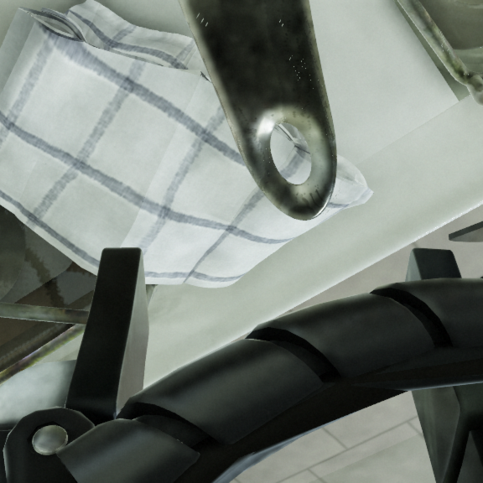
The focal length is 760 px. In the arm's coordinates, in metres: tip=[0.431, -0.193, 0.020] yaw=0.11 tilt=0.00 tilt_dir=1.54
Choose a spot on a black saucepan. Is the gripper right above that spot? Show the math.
Black saucepan: at (288, 80)
Going straight down, the gripper lands at: (268, 157)
Error right in the image ≈ 0.004 m
Error up in the image ≈ 0.021 m
Image right, in the arm's axes = (cos(yaw), sin(yaw)) = (cos(0.11), sin(0.11)) = (0.994, 0.110)
Image up, in the arm's axes = (-sin(yaw), cos(yaw)) = (-0.110, 0.994)
Move = error right × image right + error up × image up = 0.004 × (0.994, 0.110) + 0.021 × (-0.110, 0.994) = (0.002, 0.021) m
Goal = tip + move = (0.431, -0.193) + (0.002, 0.021) = (0.433, -0.172) m
Distance to move = √(0.002² + 0.021²) = 0.021 m
Lined up (within 0.02 m)? 0.021 ≥ 0.02, so no
